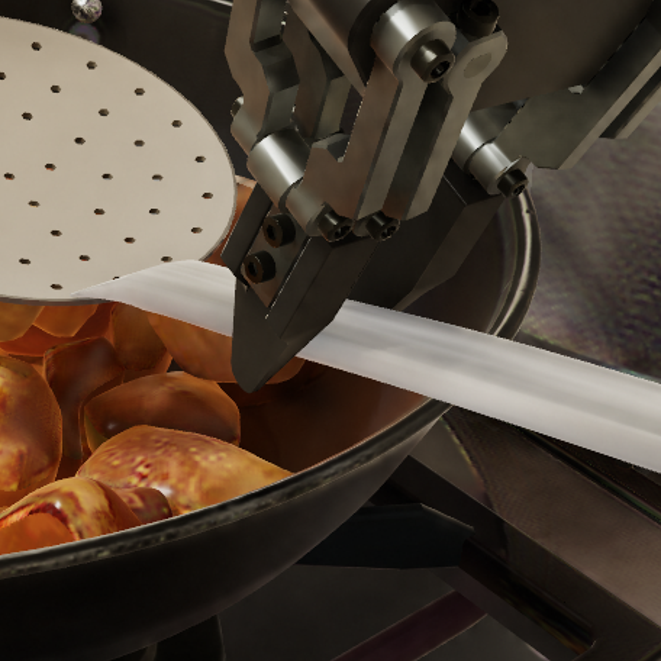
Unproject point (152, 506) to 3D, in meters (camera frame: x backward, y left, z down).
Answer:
(-0.338, 0.043, 0.043)

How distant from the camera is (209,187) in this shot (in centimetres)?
36.5

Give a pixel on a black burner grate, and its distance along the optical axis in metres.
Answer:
(487,550), 0.410 metres

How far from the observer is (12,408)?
1.173ft

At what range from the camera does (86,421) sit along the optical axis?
0.392 metres

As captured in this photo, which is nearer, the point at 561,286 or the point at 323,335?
the point at 323,335

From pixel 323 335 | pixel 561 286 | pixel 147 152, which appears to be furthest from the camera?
pixel 561 286

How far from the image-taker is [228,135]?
19.48 inches

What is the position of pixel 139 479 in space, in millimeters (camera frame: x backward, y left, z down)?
(-351, 48, 38)

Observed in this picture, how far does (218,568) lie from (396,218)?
9.6 cm

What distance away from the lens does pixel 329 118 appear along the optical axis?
0.744 feet

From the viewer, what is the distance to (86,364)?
0.395 metres

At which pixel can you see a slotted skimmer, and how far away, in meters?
[176, 290], 0.295 meters

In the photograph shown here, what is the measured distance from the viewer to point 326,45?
19.7 cm

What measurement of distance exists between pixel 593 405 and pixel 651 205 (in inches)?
8.09

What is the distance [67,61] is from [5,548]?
0.140 metres

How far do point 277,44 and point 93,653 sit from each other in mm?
141

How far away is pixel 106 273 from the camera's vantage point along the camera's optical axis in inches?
13.04
